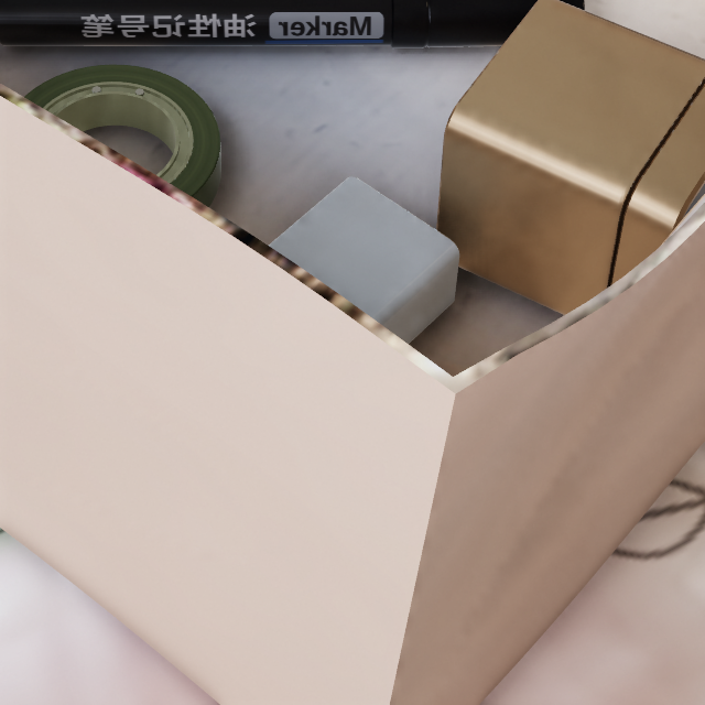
* **camera proximity the surface at 290,561 vs the surface at 64,84:** The surface at 290,561.
* **which farther the surface at 620,509 vs the surface at 317,421:** The surface at 620,509.
* **viewer distance to the gold box at 521,127:** 38.9 centimetres.
* **measured depth of the surface at 516,89:** 39.6 centimetres.
